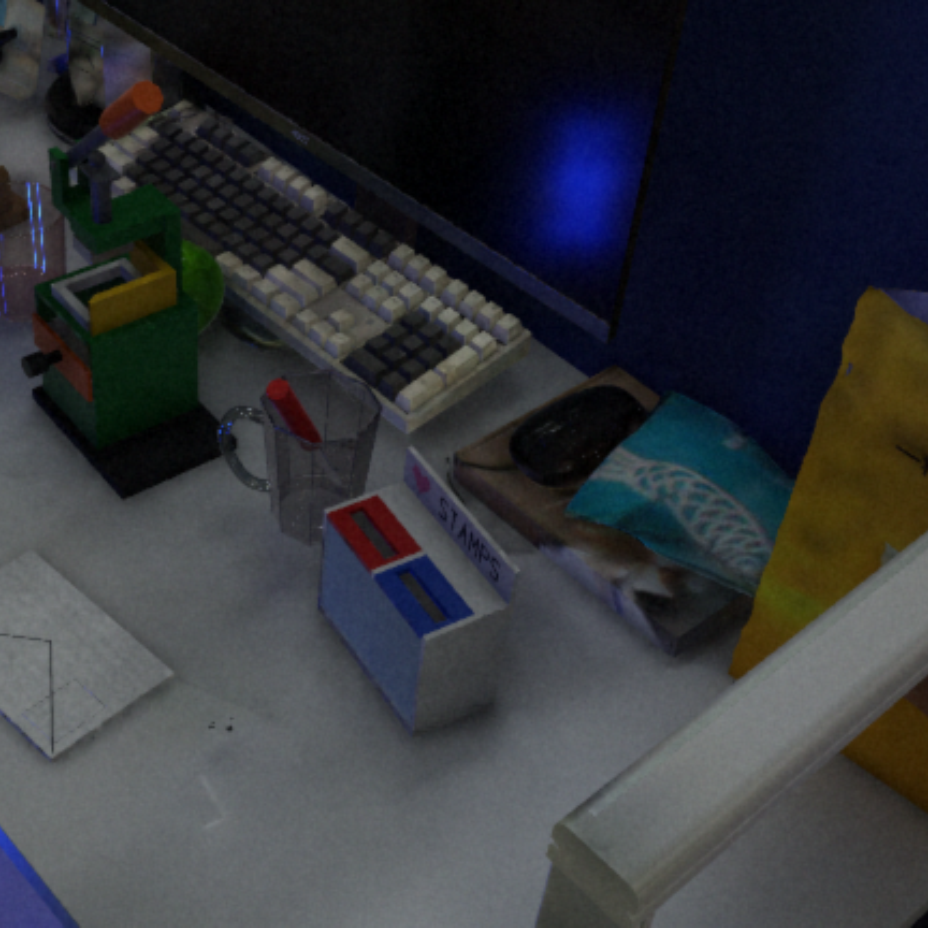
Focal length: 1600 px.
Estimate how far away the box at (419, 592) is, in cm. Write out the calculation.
Actual size ≈ 15.6 cm
Edge pixels: (351, 500), (495, 695)
Size in the image = sqrt((495 - 351)^2 + (695 - 500)^2) = 242 px
Depth = focal length * actual size / size in the image = 1600 * 15.6 / 242 = 103.1 cm
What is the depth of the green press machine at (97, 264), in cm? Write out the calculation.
Actual size ≈ 25.5 cm
Edge pixels: (76, 139), (137, 493)
Size in the image = sqrt((137 - 76)^2 + (493 - 139)^2) = 359 px
Depth = focal length * actual size / size in the image = 1600 * 25.5 / 359 = 113.6 cm
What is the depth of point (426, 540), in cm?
101.7
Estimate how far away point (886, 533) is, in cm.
91.8
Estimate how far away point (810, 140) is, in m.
1.029
